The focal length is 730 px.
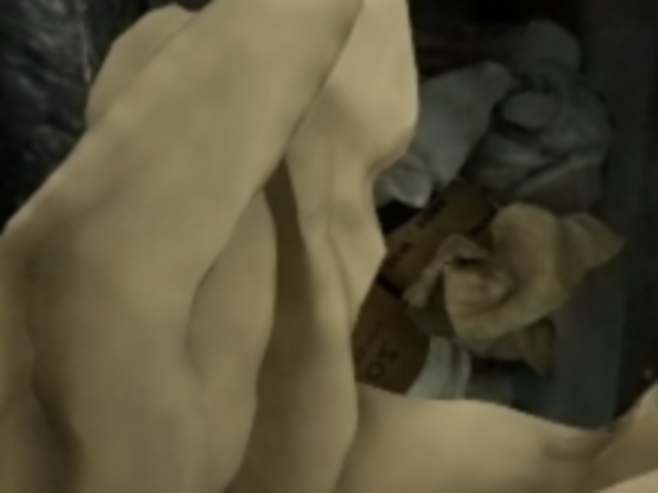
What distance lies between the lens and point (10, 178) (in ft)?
0.569

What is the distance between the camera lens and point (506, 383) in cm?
49.3

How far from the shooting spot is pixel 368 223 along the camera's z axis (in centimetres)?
7.5

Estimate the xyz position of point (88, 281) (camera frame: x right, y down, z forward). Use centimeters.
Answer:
(-1.6, 0.2, 4.9)

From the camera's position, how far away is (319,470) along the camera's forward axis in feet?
0.225

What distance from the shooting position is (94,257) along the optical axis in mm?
49

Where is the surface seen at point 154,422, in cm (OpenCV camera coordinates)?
(-1.2, 1.2, 5.0)

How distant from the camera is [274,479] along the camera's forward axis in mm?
71

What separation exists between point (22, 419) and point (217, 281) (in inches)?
0.72

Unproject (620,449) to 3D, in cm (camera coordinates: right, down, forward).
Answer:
(2.6, 1.8, 6.4)

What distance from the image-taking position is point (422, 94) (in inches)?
14.41

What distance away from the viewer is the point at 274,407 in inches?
2.84

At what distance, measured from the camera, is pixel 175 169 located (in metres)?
0.046
